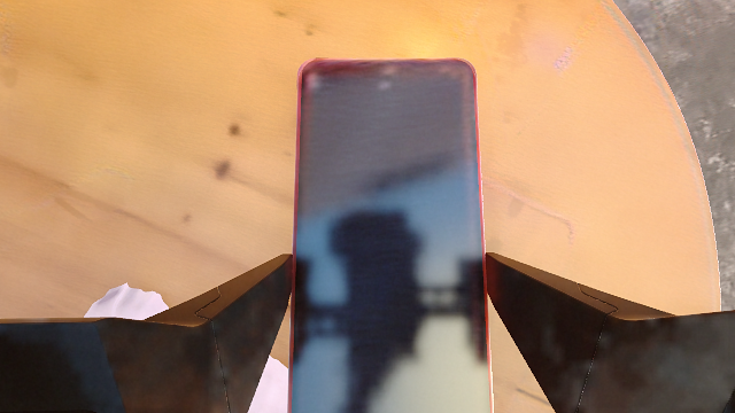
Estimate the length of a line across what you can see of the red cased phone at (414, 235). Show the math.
True span ≈ 7.5 cm
Edge pixels: (293, 235), (484, 235)
Span in the image = 484 - 293 = 191 px
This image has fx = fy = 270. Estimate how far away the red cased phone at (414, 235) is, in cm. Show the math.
Depth = focal length * true span / span in the image = 270 * 7.5 / 191 = 10.6 cm
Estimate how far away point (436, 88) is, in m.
0.114
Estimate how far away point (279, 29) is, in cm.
19.6
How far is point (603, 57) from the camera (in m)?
0.204
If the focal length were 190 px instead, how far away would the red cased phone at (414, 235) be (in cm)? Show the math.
Depth = focal length * true span / span in the image = 190 * 7.5 / 191 = 7.5 cm
